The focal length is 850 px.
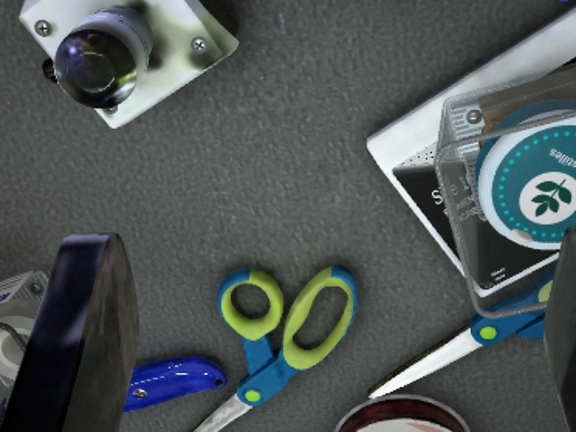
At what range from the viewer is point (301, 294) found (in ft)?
1.725

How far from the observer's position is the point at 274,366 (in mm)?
554

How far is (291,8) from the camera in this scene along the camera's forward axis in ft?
1.462

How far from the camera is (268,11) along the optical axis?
448 millimetres

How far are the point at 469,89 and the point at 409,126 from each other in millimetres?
38

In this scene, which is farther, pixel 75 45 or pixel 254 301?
pixel 254 301

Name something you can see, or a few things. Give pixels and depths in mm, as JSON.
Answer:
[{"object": "blue box cutter", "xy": [155, 384], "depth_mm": 566}]

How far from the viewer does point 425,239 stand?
51.0 cm

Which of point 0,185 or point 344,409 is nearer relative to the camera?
point 0,185

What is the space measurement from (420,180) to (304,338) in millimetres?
145

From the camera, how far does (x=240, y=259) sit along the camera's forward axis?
1.727 feet

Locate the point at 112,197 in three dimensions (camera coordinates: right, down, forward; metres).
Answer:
(-0.106, -0.011, 0.511)

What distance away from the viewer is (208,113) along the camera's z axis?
0.479 m

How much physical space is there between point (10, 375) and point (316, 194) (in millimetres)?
236

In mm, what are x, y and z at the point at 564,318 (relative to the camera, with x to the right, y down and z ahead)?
(37, 14, 114)

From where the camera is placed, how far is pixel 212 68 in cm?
46.5

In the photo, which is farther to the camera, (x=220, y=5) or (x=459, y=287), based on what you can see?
(x=459, y=287)
